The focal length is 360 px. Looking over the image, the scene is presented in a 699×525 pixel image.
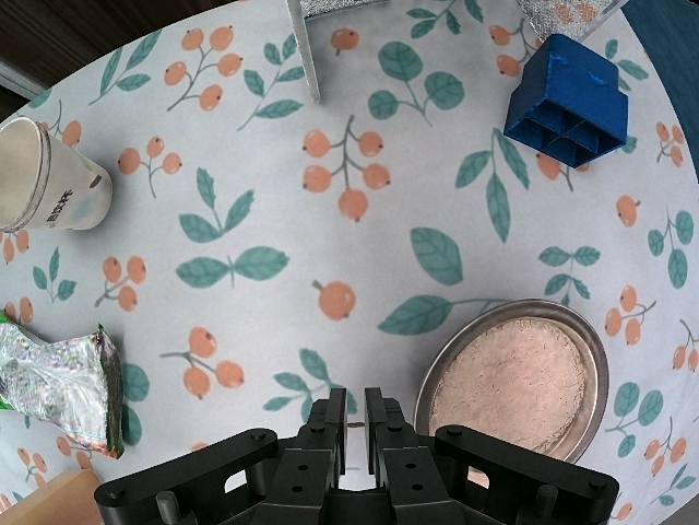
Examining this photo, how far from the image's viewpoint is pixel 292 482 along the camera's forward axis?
6.9cm

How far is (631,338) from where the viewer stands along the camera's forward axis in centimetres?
22.4

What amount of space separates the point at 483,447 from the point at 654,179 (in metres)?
0.288

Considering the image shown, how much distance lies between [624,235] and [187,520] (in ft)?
1.018

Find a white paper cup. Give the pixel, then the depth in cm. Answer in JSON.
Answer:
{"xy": [72, 195], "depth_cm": 18.0}

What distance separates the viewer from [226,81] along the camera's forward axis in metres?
0.230

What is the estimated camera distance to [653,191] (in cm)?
22.5

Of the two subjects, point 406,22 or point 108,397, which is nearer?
point 108,397

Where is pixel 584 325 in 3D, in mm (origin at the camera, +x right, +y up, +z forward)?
(143, -38, 186)

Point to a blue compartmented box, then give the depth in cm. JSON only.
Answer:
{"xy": [573, 119], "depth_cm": 18.2}

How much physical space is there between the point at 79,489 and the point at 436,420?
0.931 feet

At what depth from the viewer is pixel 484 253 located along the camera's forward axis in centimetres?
22.7

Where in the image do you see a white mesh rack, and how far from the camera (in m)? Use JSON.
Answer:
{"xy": [296, 24], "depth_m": 0.134}

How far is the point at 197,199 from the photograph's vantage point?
22.8 centimetres

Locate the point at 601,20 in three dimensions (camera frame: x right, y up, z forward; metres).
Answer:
(0.159, 0.152, 0.153)

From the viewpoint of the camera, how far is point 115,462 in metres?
0.224

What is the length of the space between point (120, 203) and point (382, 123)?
0.649 ft

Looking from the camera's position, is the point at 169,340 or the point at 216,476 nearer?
the point at 216,476

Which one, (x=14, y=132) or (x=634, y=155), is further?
(x=634, y=155)

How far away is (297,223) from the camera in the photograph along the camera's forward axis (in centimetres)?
22.8

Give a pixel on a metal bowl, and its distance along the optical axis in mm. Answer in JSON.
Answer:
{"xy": [494, 316], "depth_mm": 187}
